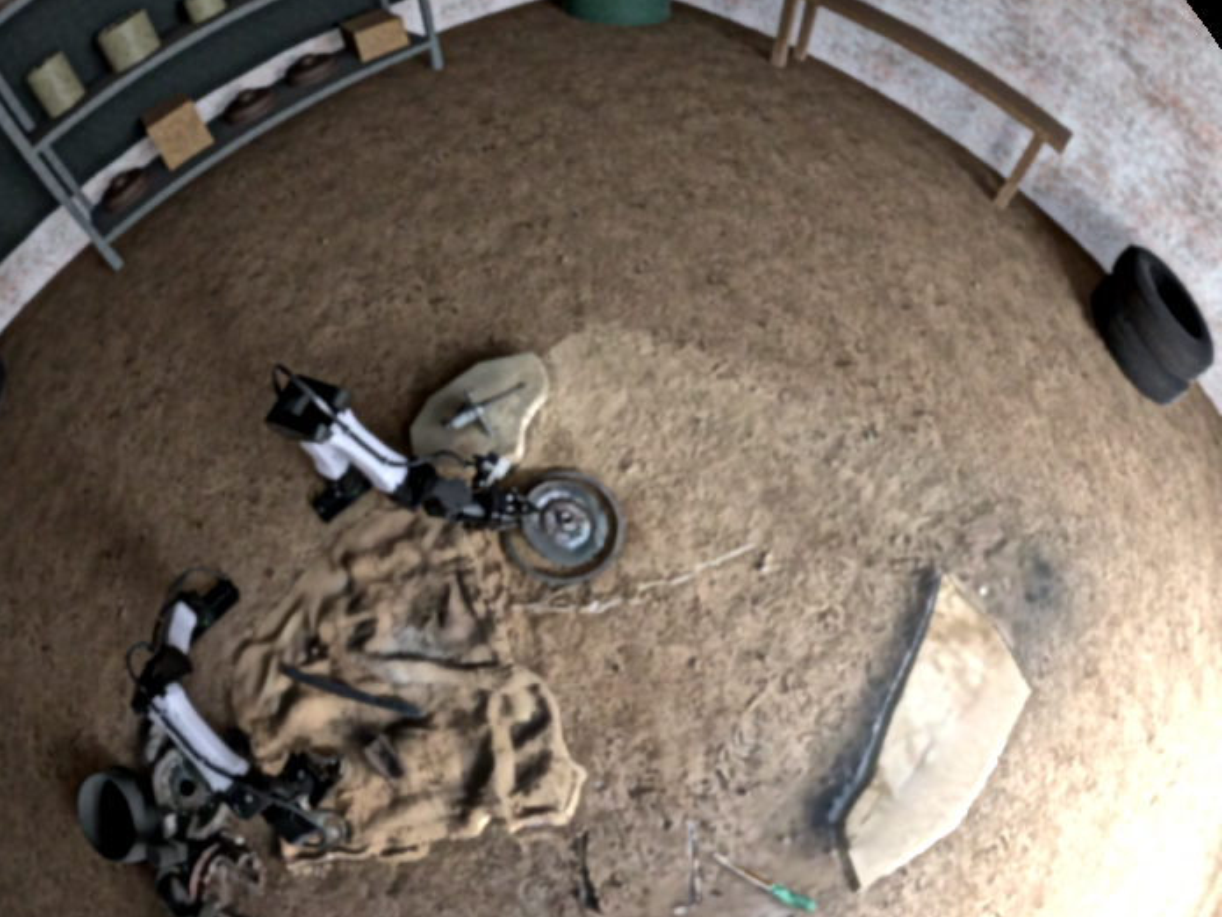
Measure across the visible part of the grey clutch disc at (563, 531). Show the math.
Actual size ≈ 17.7 cm
Edge pixels: (563, 481), (563, 565)
Apparent size = 565 - 481 = 84 px
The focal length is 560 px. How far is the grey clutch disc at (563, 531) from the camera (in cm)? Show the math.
Depth = focal length * actual size / apparent size = 560 * 17.7 / 84 = 118.0 cm
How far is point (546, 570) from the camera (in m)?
1.122
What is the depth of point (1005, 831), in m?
0.822
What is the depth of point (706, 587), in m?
1.091
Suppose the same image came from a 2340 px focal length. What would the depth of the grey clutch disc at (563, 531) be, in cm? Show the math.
Depth = focal length * actual size / apparent size = 2340 * 17.7 / 84 = 493.1 cm
